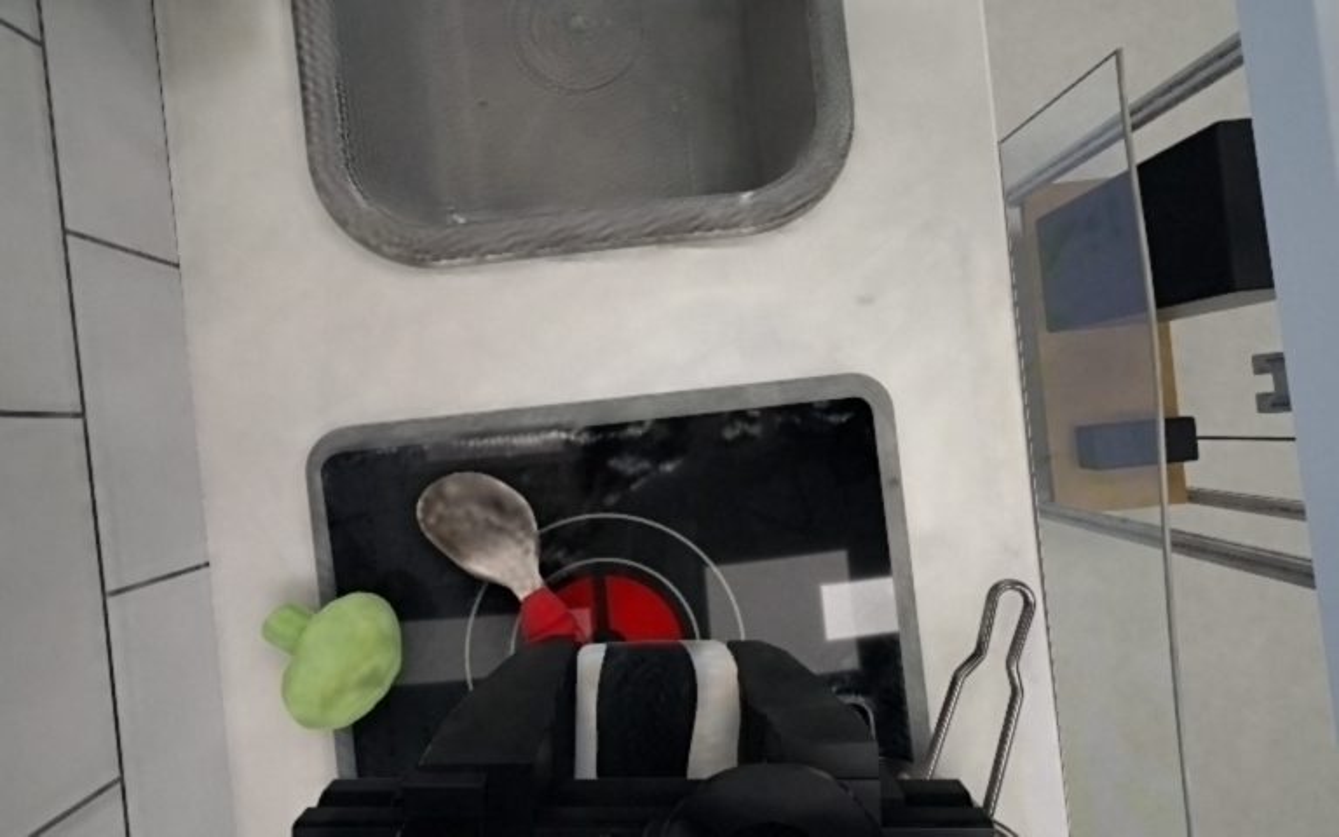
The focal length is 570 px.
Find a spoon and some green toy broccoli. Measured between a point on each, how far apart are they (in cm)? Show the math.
Spoon: pixel (480, 536), depth ≈ 18.5 cm
Green toy broccoli: pixel (319, 646), depth ≈ 15.6 cm
Difference across the image ≈ 4.2 cm
Depth difference = 18.5 − 15.6 = 2.9 cm
Total distance = √(difference across the image² + depth difference²) = √(4.2² + 2.9²) = 5.1 cm
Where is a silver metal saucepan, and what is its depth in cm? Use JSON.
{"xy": [924, 773], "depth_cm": 15.8}
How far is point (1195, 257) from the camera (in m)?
0.559
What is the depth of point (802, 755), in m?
0.080
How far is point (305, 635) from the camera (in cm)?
15.8
